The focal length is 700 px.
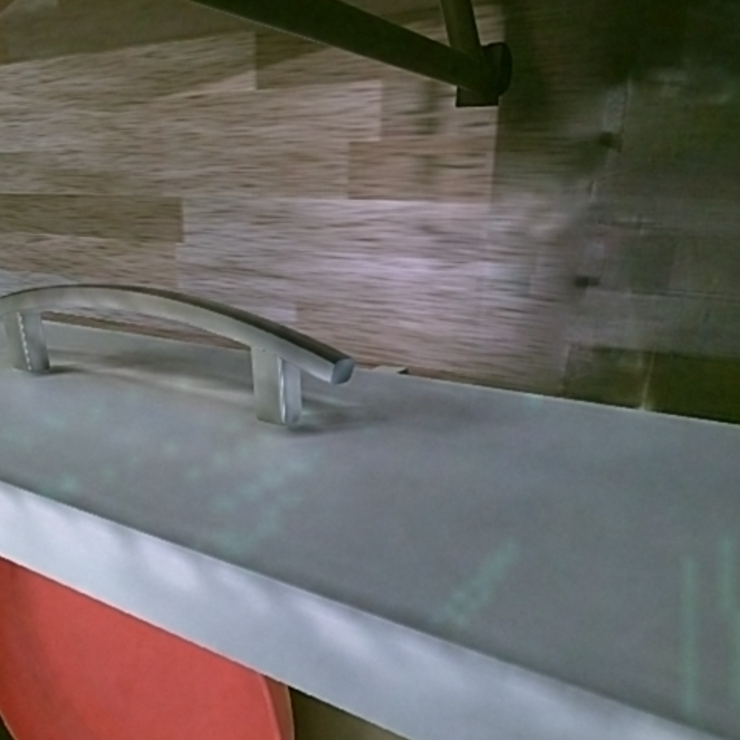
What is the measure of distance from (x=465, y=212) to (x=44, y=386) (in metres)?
0.80

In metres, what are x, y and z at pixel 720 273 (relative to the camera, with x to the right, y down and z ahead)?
(0.385, -0.103, 0.817)

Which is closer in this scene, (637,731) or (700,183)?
(637,731)

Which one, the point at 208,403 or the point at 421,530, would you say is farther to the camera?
the point at 208,403

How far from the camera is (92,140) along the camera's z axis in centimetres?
125.4

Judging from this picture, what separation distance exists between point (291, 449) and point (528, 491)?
0.05 m

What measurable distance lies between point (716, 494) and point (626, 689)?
6.8 cm

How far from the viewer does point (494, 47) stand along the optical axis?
81.3 cm

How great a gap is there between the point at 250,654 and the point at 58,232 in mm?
1404

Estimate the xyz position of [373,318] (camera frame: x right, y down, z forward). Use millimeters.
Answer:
(4, -72, 1043)

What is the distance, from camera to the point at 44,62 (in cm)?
127.4

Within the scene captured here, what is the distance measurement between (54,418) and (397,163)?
863 millimetres

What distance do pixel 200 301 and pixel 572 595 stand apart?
0.375ft

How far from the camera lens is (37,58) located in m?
1.28

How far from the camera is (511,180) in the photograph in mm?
910

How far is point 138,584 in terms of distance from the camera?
0.392 ft

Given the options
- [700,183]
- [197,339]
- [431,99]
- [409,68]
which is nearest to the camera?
[409,68]

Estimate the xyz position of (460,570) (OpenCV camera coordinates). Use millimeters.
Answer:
(14, 31, 106)

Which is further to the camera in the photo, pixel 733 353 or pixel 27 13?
pixel 27 13

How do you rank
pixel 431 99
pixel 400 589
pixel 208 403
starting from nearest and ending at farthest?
pixel 400 589
pixel 208 403
pixel 431 99

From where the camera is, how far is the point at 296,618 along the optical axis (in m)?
0.10

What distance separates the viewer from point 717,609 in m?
0.10

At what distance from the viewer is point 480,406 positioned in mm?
191
